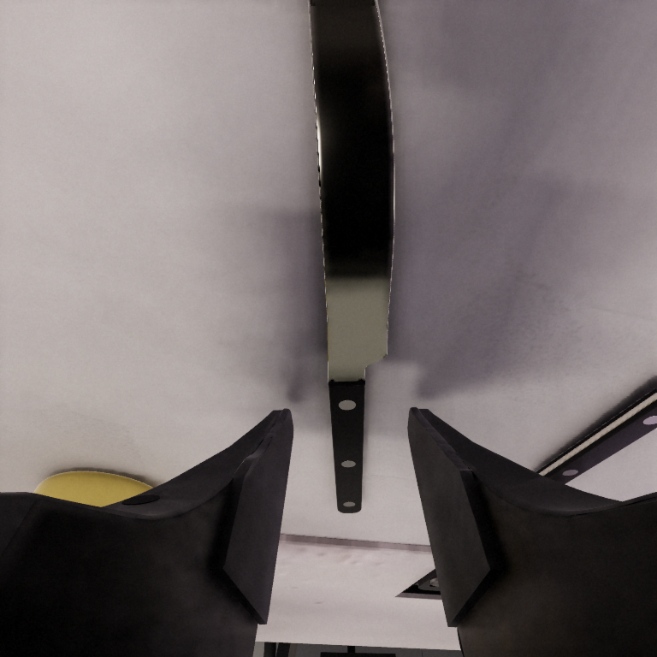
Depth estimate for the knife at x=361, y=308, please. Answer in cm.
It's about 11.6 centimeters away.
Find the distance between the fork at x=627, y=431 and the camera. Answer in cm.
Roughly 15.1 centimeters.
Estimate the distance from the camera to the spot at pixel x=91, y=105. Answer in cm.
I'd estimate 8.2 centimeters.
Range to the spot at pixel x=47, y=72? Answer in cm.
About 7.8 centimeters.
